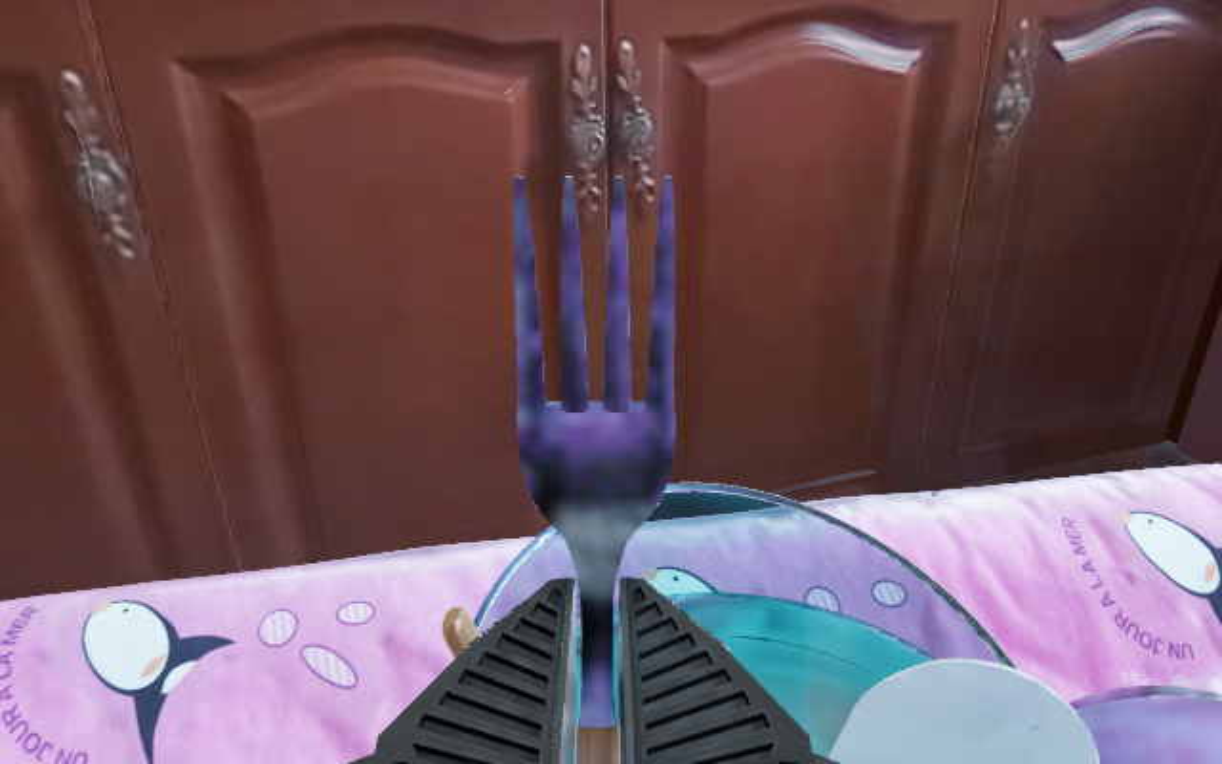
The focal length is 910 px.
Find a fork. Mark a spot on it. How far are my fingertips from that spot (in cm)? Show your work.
Where the fingertips would meet: pixel (597, 644), depth ~ 16.3 cm
Fork: pixel (611, 455), depth ~ 15.2 cm
Ahead = object depth - fingertip depth = 15.2 - 16.3 = -1.1 cm
Right of the fingertips ~ 0.3 cm
Down from the fingertips ~ -3.5 cm
Straight-line distance = sqrt(ahead**2 + right**2 + down**2) = sqrt((-1.1)**2 + 0.3**2 + (-3.5)**2) = 3.7 cm
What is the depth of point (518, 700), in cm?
13.4
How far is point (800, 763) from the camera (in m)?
0.12
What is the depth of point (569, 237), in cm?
13.0
